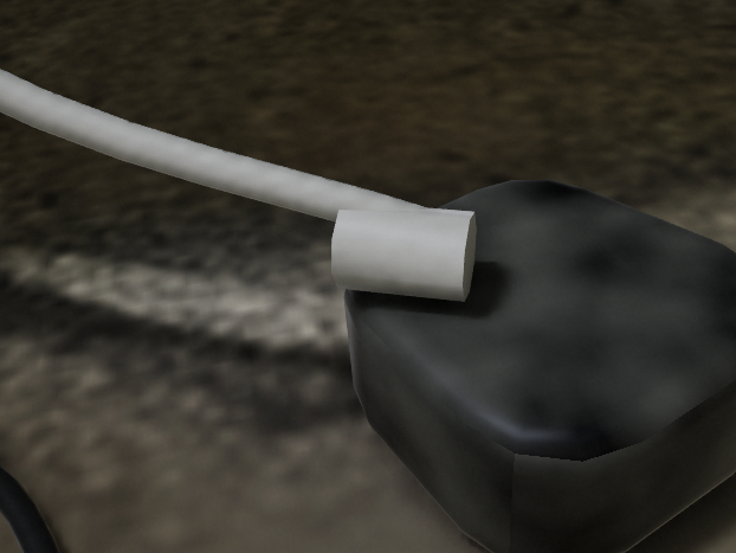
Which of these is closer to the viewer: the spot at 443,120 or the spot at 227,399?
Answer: the spot at 227,399
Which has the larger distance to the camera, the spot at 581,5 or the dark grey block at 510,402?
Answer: the spot at 581,5
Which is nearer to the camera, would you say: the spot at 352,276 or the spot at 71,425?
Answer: the spot at 352,276
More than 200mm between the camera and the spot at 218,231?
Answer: yes
